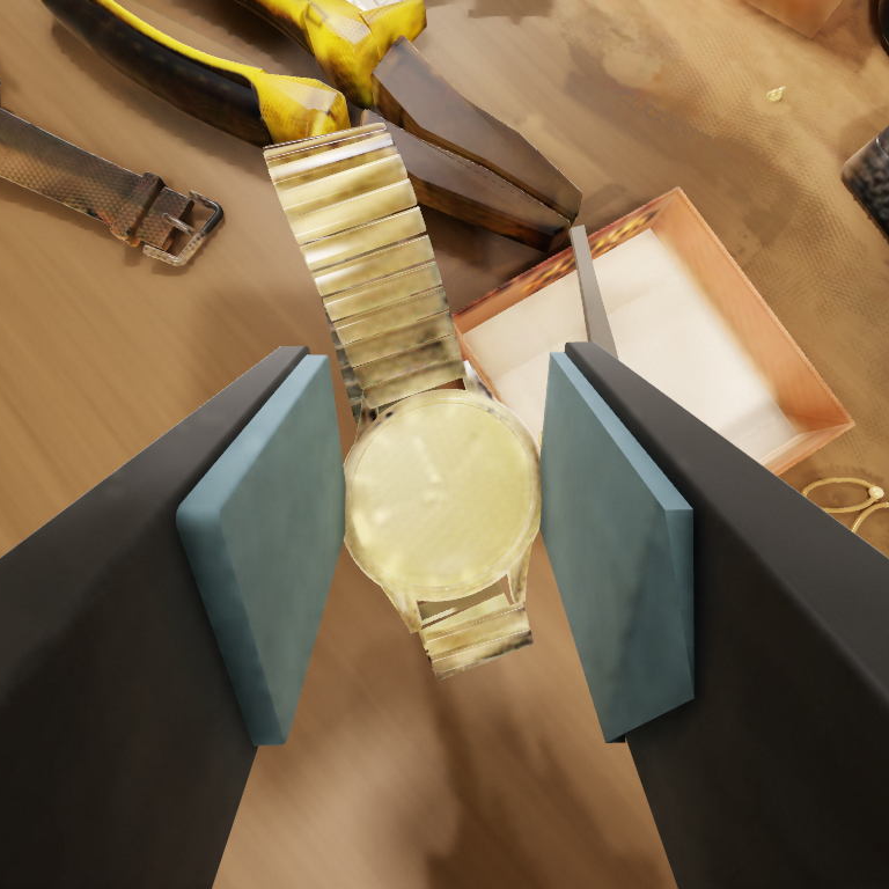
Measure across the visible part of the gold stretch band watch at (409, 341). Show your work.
Real size ≈ 8.3 cm
Endpoints: (365, 125), (477, 665)
Apparent size = √((477 − 365)² + (665 − 125)²) = 551 px
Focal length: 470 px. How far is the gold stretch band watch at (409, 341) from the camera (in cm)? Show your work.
Distance = focal length × real size / apparent size = 470 × 8.3 / 551 = 7.1 cm
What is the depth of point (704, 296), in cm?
15.8
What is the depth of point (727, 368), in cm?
15.6
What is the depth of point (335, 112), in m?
0.148
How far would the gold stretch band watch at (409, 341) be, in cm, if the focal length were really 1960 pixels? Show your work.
Distance = focal length × real size / apparent size = 1960 × 8.3 / 551 = 29.5 cm
